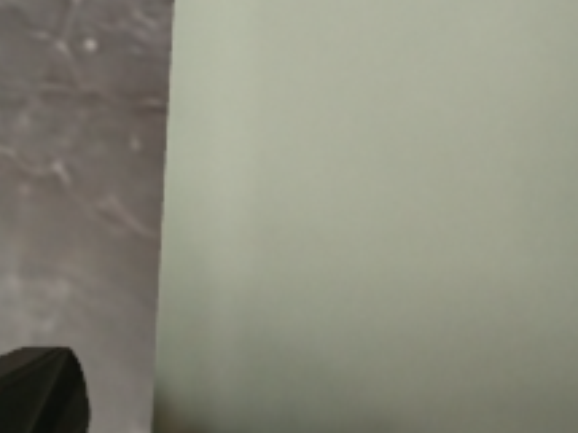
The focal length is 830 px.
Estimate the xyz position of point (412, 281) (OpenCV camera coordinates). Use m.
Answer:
(0.013, 0.007, 0.086)

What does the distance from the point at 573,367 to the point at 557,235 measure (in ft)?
0.04

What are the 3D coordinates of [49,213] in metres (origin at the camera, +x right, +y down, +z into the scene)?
(-0.036, -0.001, 0.143)

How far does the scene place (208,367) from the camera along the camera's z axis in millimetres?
90

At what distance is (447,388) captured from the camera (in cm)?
8.4

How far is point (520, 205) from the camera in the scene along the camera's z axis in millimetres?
84

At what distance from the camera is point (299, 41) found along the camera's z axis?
90 millimetres

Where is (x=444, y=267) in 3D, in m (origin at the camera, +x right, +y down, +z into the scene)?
(0.016, 0.005, 0.085)

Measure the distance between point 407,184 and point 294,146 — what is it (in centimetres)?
1.3

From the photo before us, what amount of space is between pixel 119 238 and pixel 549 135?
0.08 metres

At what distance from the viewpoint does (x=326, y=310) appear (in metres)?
0.09

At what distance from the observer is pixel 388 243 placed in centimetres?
8.6

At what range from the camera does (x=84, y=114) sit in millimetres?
143

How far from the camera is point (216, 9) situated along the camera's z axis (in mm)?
94

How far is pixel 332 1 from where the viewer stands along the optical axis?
0.09m
